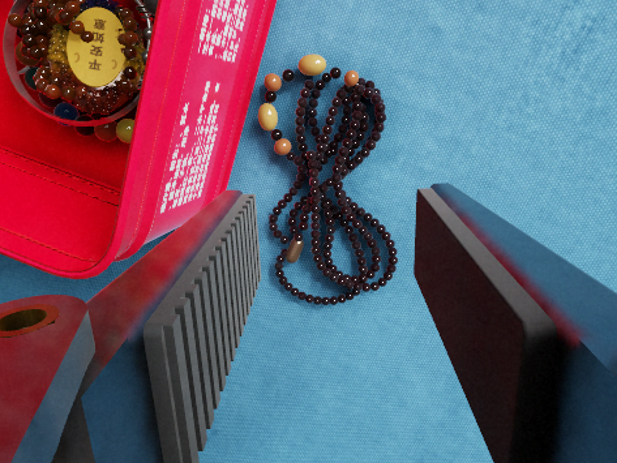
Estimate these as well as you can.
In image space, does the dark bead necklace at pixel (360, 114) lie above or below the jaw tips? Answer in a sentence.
In the picture, the dark bead necklace at pixel (360, 114) is above the jaw tips.
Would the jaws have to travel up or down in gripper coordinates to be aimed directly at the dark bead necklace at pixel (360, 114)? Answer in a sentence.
In the gripper's frame, the vertical direction toward the dark bead necklace at pixel (360, 114) is up.
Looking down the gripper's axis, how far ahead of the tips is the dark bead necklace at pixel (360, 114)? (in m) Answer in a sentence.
The forward offset of the dark bead necklace at pixel (360, 114) from the gripper's fingertips along the gripper's axis is 0.056 meters.
